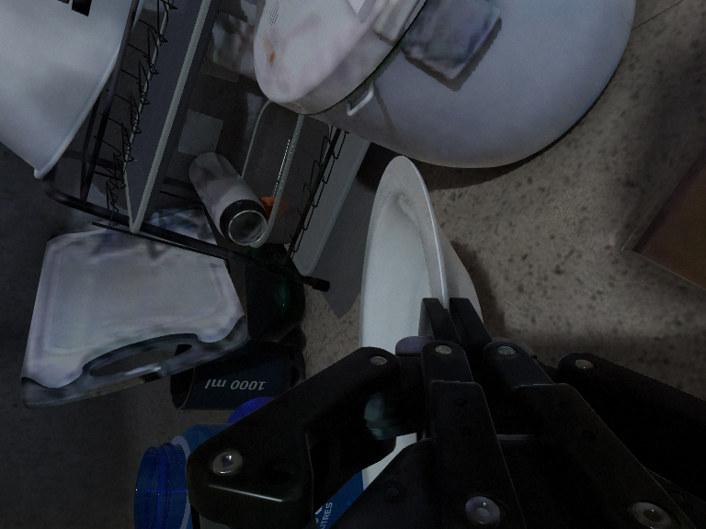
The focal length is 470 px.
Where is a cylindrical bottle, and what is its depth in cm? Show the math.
Pixel: (221, 203)
Edge pixels: (208, 213), (247, 184)
Span in pixels = √((247 − 208)² + (213 − 184)²) = 49 px
Real span ≈ 7.0 cm
Distance = focal length × real span / span in pixels = 470 × 7.0 / 49 = 67.1 cm
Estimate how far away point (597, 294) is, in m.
0.377
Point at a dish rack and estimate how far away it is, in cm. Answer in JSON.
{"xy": [177, 64], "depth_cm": 60.8}
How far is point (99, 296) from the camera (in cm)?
60.2
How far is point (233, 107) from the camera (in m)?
0.788
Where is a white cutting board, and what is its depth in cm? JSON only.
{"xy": [148, 281], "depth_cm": 62.7}
